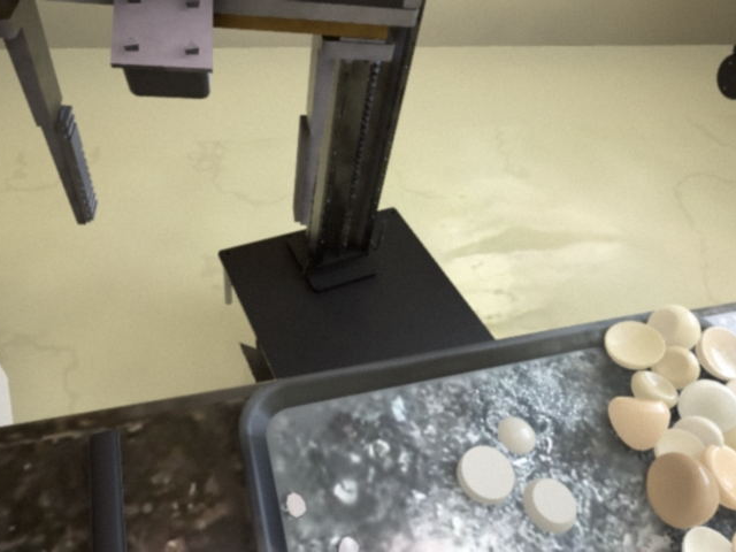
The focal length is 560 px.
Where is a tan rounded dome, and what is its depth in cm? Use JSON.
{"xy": [694, 491], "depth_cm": 37.8}
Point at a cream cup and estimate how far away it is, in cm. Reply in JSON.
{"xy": [630, 350], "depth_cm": 48.1}
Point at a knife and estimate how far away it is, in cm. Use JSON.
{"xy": [113, 522], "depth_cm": 34.7}
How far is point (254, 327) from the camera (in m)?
1.222
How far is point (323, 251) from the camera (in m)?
1.264
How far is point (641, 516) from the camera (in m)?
0.401
